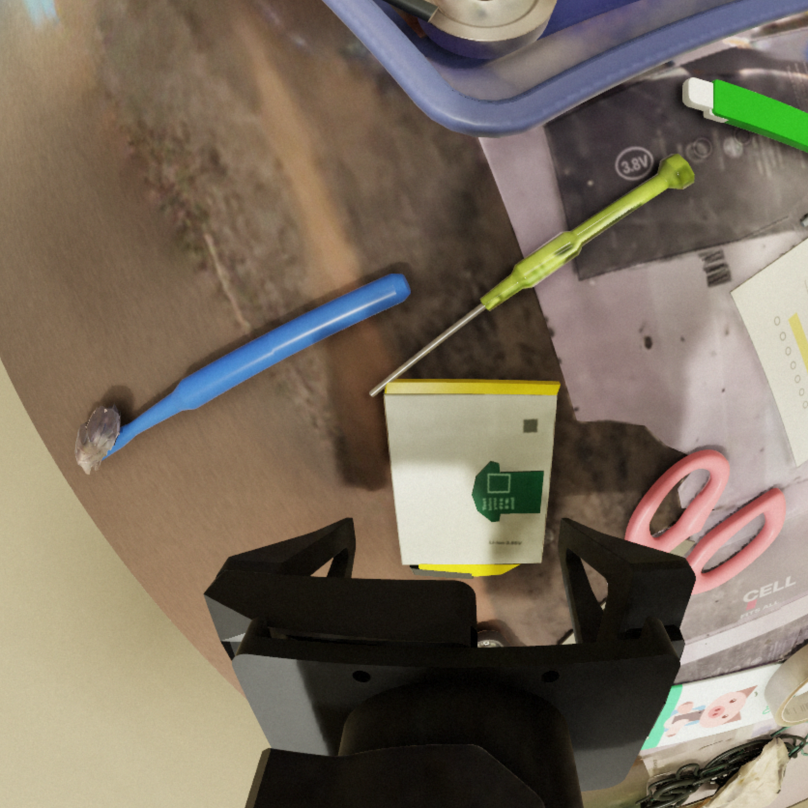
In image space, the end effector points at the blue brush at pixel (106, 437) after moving up.
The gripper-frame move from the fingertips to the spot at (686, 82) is 8.8 centimetres to the right, 18.8 centimetres up and 0.7 centimetres forward.
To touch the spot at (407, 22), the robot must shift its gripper 1.8 centimetres to the left, 20.6 centimetres up and 1.1 centimetres forward.
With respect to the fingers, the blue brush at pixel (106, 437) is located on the left.
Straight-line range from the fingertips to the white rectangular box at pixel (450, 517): 2.2 centimetres.
